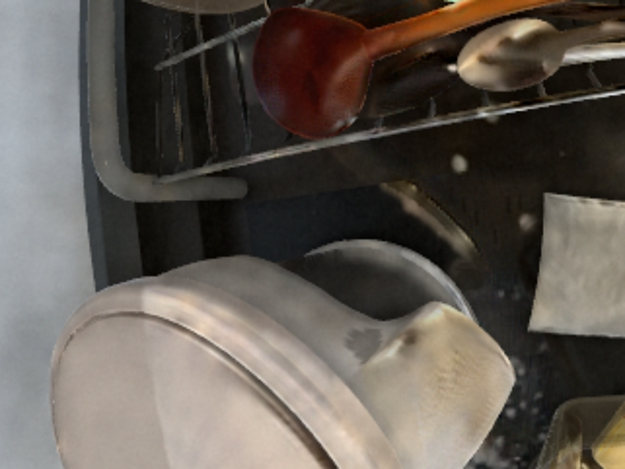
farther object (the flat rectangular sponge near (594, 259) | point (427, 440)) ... the flat rectangular sponge near (594, 259)
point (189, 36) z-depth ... 33.5 cm
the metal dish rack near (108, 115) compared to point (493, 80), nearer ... point (493, 80)
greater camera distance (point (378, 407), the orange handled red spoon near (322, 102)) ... the orange handled red spoon near (322, 102)
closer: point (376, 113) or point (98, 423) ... point (98, 423)
